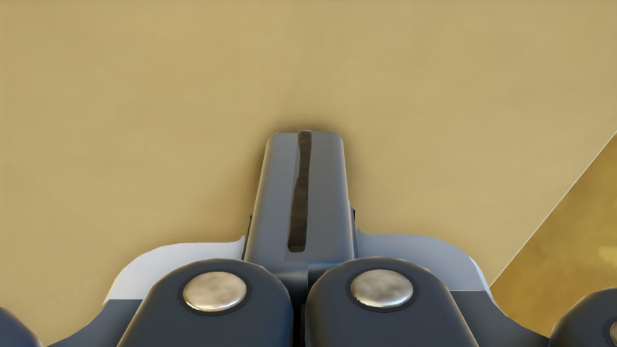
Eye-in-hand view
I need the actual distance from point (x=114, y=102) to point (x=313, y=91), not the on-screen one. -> 1.1 inches
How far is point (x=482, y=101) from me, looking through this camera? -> 3.6 inches
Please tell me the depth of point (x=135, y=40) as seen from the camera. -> 3.0 inches
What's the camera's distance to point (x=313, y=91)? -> 3.3 inches
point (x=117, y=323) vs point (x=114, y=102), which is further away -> point (x=114, y=102)
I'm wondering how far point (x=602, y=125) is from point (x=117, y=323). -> 3.3 inches
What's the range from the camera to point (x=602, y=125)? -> 3.8 inches
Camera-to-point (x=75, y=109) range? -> 3.1 inches
